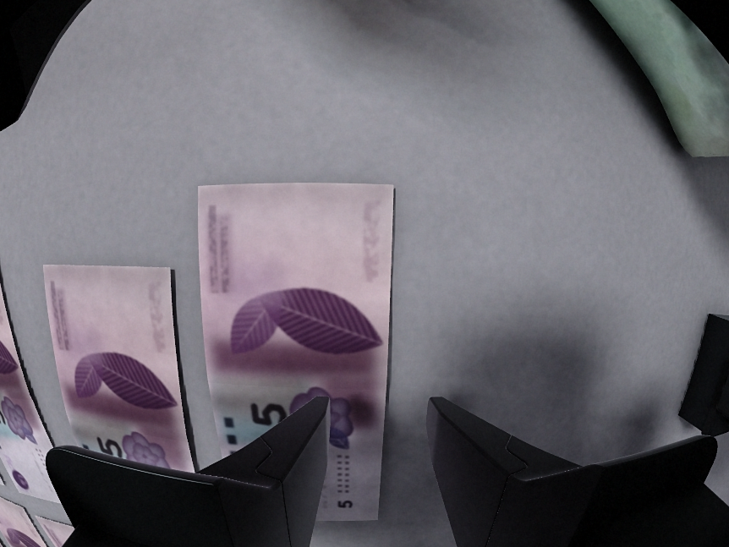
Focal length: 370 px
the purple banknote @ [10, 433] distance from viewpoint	118 millimeters
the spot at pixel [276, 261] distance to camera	115 millimeters
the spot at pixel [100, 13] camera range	84 millimeters
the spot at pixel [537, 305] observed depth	125 millimeters
